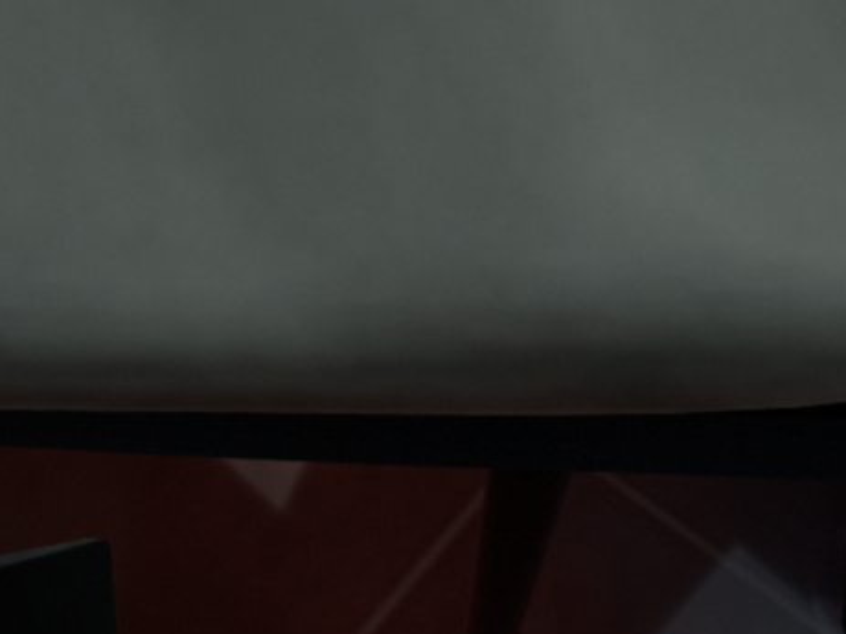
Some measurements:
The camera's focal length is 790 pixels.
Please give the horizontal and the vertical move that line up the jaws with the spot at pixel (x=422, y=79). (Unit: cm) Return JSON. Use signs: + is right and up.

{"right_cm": -0.7, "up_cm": 5.8}

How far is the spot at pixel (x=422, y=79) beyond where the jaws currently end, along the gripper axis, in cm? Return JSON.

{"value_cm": 0.7}

